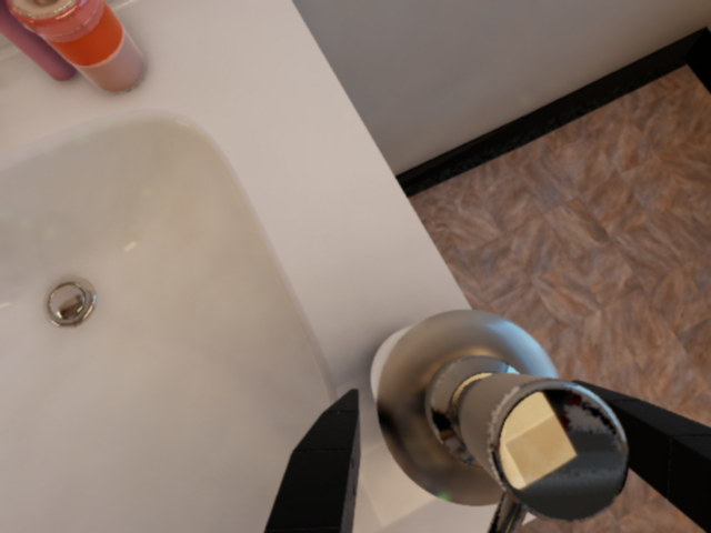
Let me check the distance from the orange pink container at pixel <109, 50> to the sink drain stopper at pixel <72, 305>. [centimeters] A rough figure will do.
Answer: A string stretched from the orange pink container at pixel <109, 50> to the sink drain stopper at pixel <72, 305> would measure 26 cm.
Let me check the distance from point <629, 263> to point <669, 518>. [centimeters] A rough figure will do.
Answer: A string stretched from point <629, 263> to point <669, 518> would measure 64 cm.
Let me check the distance from point <220, 112> to point <493, 251>. [centimeters] A rough figure will do.
Answer: A string stretched from point <220, 112> to point <493, 251> would measure 97 cm.
Let me check the distance from point <709, 148> to point <250, 39>. [centimeters] A rough figure will do.
Answer: A string stretched from point <709, 148> to point <250, 39> would measure 144 cm.
Is the orange pink container at pixel <109, 50> nearer the camera than the sink drain stopper at pixel <72, 305> is?
Answer: yes
Can you tell how far point <669, 518> is from the camera? [centimeters] A rough figure will do.
Answer: Relative to the camera, point <669, 518> sits at a depth of 98 cm.
Tell me the distance between the camera and point <493, 251>. [centimeters] A rough figure will do.
Answer: The camera is separated from point <493, 251> by 113 cm.
